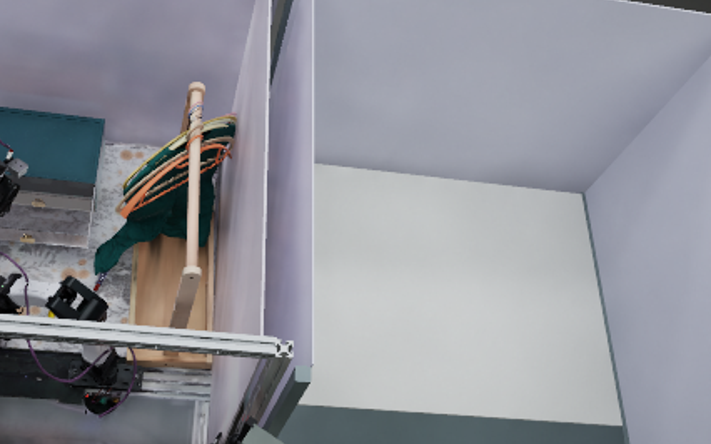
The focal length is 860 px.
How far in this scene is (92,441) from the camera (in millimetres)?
2240

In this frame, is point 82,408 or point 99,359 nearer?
point 99,359

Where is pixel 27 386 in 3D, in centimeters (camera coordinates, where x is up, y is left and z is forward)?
(-44.5, 89.2, 226.2)

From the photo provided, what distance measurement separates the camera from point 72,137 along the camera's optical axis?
2489 millimetres

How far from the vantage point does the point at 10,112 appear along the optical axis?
2.479 metres

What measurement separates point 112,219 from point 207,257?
1.057 feet

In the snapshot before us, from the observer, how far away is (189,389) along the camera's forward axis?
2375 mm

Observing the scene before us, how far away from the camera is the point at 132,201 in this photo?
82.81 inches

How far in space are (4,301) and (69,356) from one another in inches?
13.02

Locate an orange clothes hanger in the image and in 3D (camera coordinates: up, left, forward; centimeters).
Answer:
(142, 192), at (7.3, 53.2, 209.8)

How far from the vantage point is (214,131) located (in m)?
2.260

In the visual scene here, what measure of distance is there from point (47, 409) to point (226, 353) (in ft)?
3.544

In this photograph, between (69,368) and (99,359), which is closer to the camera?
(99,359)

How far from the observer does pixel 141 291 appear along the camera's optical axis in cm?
246.9

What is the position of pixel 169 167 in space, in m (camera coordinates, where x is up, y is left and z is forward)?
(0.135, 0.468, 2.114)

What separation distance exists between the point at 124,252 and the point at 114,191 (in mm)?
217

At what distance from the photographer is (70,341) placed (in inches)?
53.28
